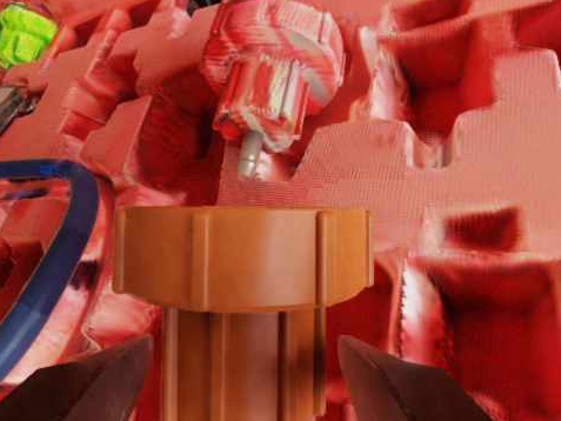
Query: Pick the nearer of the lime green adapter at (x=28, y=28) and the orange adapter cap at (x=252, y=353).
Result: Closer: the orange adapter cap
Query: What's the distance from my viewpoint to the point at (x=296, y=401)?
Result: I'd estimate 8.6 cm.
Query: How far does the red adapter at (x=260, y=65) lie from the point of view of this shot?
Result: Estimated at 15.9 cm.
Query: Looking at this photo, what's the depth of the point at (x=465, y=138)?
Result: Roughly 14.2 cm from the viewpoint.
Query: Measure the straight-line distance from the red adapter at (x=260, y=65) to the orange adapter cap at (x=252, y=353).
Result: roughly 11.7 cm
